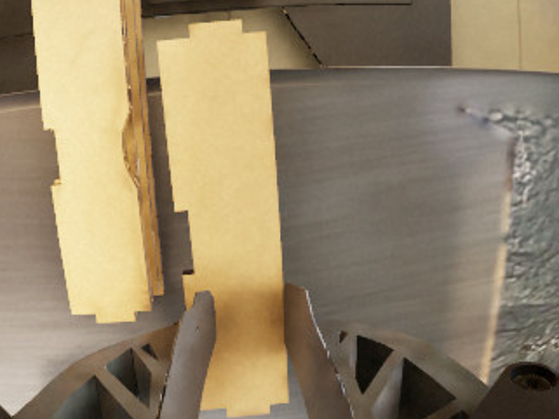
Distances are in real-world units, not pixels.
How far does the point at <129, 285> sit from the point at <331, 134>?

6.9 cm

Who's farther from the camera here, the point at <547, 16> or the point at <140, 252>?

the point at <547, 16>

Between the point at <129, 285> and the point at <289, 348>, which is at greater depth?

the point at <129, 285>

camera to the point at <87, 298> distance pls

14.0 cm

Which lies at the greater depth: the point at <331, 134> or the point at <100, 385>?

the point at <331, 134>

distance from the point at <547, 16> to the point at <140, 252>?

100.1 cm

